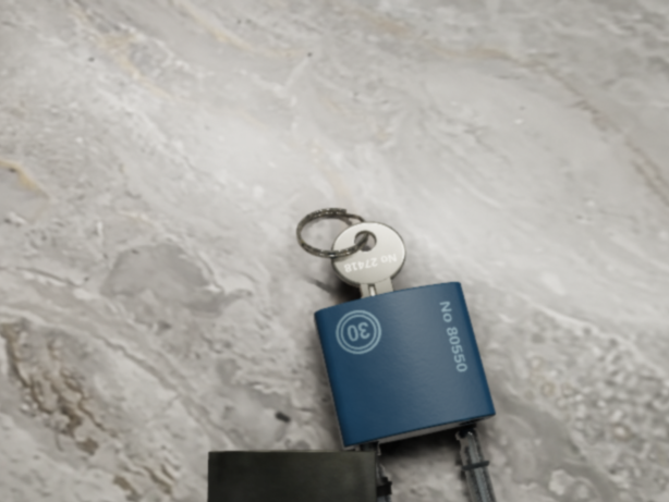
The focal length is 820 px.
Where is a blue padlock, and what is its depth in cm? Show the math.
Location: (409, 337)
Endpoints: (340, 438), (492, 400)
Size in the image = √((492 − 340)² + (438 − 400)²) = 157 px
True size ≈ 3.7 cm
Distance from the camera = focal length × true size / size in the image = 820 × 3.7 / 157 = 19.3 cm
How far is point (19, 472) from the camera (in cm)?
20.2
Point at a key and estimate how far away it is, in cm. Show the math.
Location: (379, 267)
Endpoints: (334, 270), (375, 222)
Size in the image = √((375 − 334)² + (270 − 222)²) = 63 px
True size ≈ 1.7 cm
Distance from the camera = focal length × true size / size in the image = 820 × 1.7 / 63 = 22.1 cm
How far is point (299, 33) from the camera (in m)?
0.232
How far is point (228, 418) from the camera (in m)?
0.206
